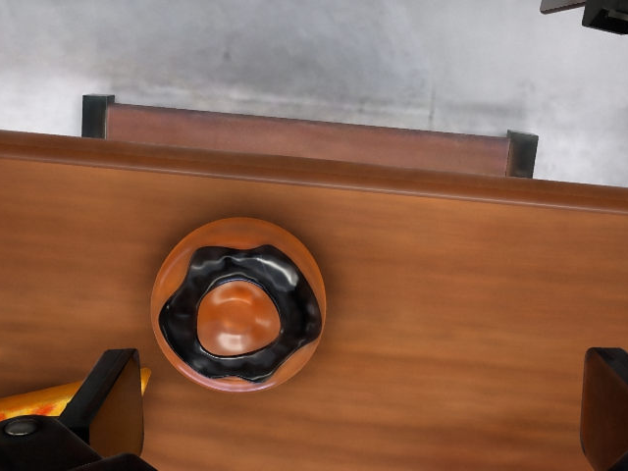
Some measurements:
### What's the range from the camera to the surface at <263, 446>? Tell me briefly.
The surface at <263, 446> is at a depth of 12.9 inches.

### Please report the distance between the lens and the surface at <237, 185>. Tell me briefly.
The estimated depth of the surface at <237, 185> from the camera is 11.9 inches.

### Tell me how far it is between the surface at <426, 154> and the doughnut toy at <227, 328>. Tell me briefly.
From the surface at <426, 154> to the doughnut toy at <227, 328> it is 29.1 inches.

